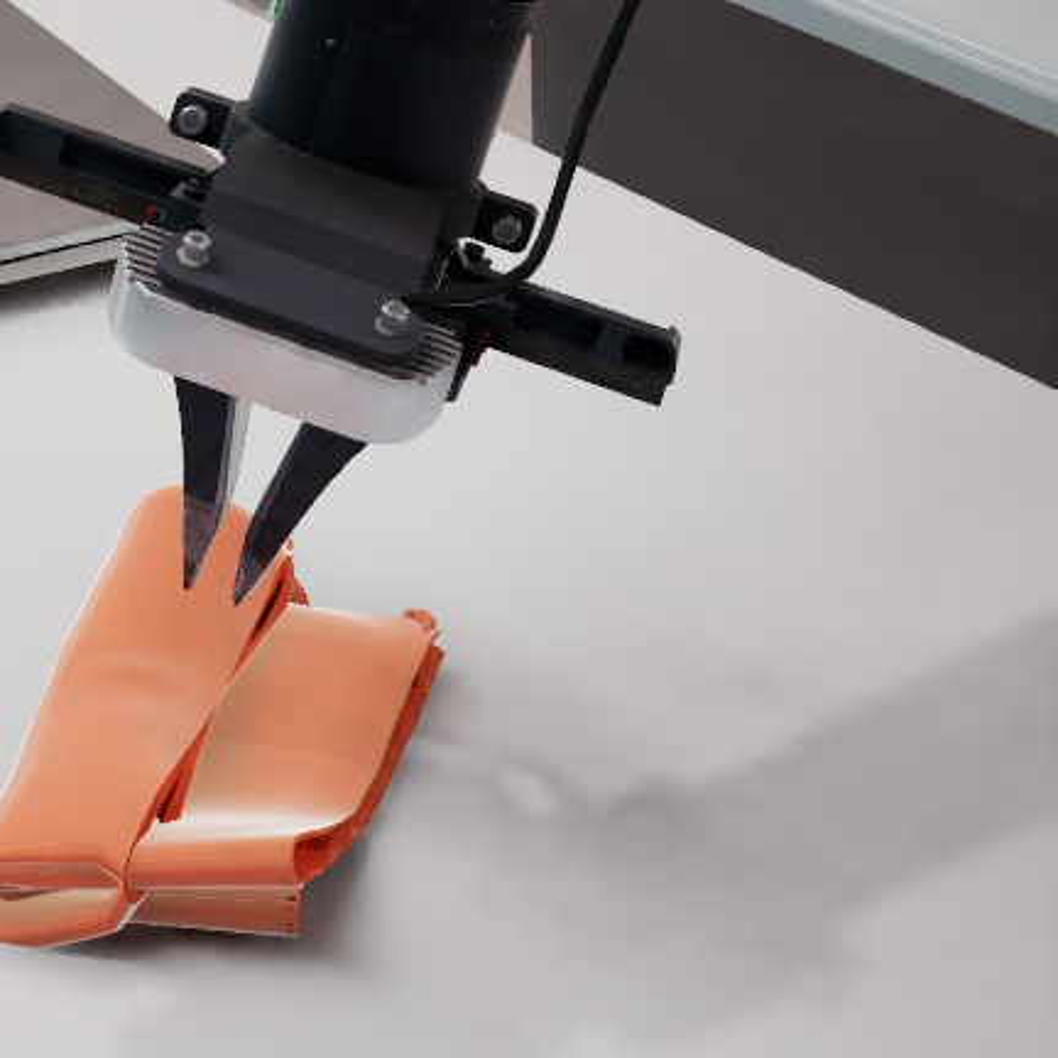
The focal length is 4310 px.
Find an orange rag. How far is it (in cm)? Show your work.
Location: (224, 704)
Edges: (46, 687), (352, 840)
Apparent span = √((352 − 46)² + (840 − 687)²) = 342 px
Real span ≈ 8.1 cm
Depth = focal length × real span ÷ apparent span = 4310 × 8.1 ÷ 342 = 102.1 cm
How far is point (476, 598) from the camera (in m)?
1.127
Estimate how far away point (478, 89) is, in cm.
98.1
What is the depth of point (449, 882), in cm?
101.2
